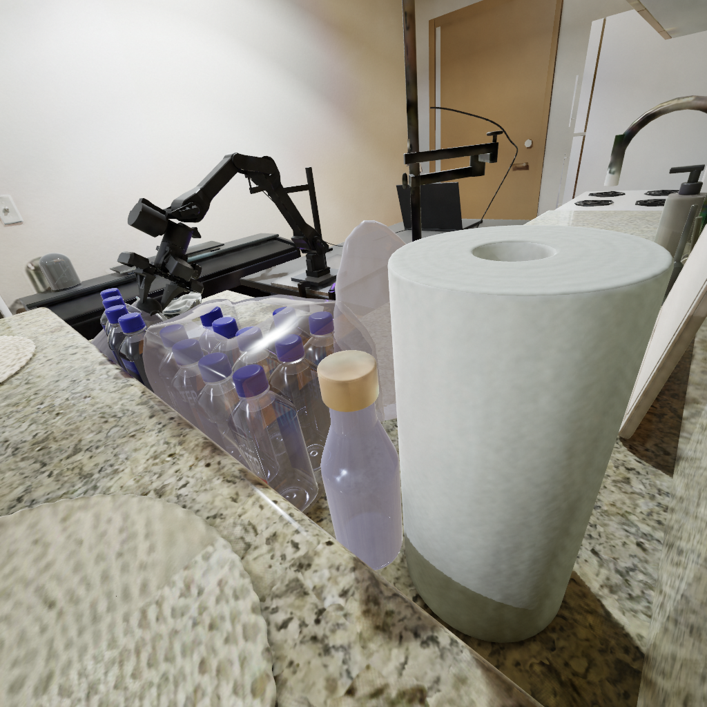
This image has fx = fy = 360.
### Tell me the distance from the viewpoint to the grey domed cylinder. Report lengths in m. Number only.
1.628

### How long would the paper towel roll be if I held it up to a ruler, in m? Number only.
0.302

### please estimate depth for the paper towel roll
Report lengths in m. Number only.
0.143

